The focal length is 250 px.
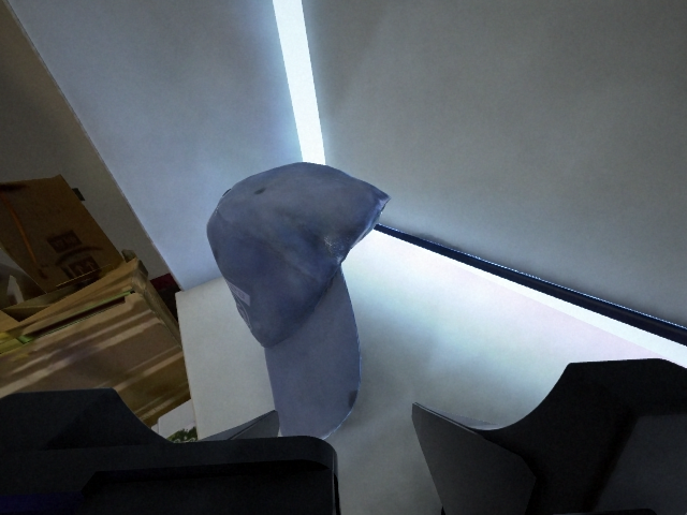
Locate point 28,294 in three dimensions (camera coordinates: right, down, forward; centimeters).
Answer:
(-140.5, 16.5, 113.0)

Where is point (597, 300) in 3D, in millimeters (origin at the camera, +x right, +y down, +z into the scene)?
(262, 45, 261)

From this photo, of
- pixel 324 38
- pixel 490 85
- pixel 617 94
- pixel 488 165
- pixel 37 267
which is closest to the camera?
pixel 617 94

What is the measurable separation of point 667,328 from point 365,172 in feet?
1.32

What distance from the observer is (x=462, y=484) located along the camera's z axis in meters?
0.09

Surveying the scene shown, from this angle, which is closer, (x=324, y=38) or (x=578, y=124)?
(x=578, y=124)

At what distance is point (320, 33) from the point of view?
402 mm

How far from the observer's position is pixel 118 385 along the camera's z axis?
68.9 centimetres

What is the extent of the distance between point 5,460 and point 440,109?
1.231 ft

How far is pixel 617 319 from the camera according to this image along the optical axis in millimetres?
252

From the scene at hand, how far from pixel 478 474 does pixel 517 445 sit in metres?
0.03

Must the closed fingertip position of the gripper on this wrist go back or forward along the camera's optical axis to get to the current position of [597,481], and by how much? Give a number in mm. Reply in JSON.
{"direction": "back", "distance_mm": 98}

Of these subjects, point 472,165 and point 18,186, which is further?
point 18,186

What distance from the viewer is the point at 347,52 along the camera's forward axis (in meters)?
0.37

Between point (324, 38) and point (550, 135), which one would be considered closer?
point (550, 135)

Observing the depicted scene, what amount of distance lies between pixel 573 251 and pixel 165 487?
351 millimetres

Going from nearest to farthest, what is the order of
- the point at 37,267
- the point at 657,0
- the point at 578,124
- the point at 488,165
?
1. the point at 657,0
2. the point at 578,124
3. the point at 488,165
4. the point at 37,267

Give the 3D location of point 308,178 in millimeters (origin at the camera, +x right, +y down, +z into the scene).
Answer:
(-27, -61, 196)

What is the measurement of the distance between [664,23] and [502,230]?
189 millimetres

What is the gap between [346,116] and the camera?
0.43 meters

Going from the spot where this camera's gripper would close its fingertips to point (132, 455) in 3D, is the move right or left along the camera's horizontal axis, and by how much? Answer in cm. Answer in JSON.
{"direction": "left", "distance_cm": 2.8}

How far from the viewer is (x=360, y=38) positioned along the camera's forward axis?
34.5cm

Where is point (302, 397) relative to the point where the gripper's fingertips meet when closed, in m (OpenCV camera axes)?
(-0.034, 0.025, 0.061)

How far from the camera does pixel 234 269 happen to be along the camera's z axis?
197 millimetres

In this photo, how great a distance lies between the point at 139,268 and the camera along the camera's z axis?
69.4cm

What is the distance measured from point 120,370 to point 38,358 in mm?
160

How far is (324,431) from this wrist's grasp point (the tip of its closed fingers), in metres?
0.07
